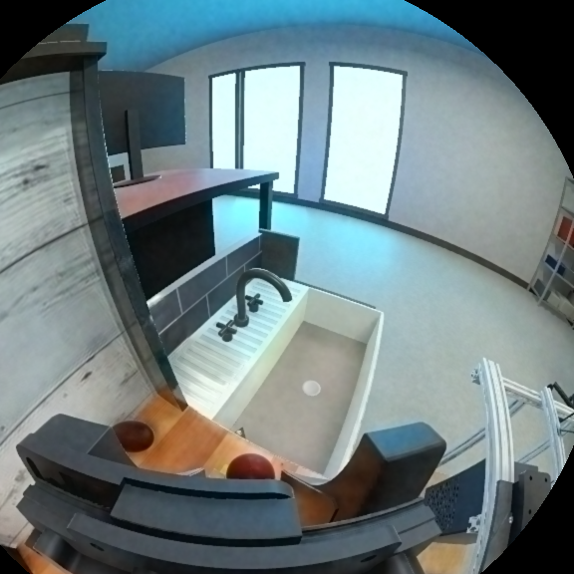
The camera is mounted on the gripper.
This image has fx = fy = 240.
- gripper centering move for the spot at pixel x=284, y=248: Right: 7.7 centimetres, then up: 16.5 centimetres.
- forward gap from fingertips along the approach axis to the spot at pixel x=143, y=463: 7.1 centimetres.
- planar end effector move to the spot at pixel x=293, y=244: Right: 9.3 centimetres, then up: 17.2 centimetres.
- the spot at pixel x=284, y=248 z distance from camera: 47.4 centimetres.
- the spot at pixel x=143, y=463 side-to-side offset from the gripper axis: Left: 11.7 centimetres.
- the spot at pixel x=293, y=244 ahead of fingertips along the gripper's axis: 36.7 centimetres.
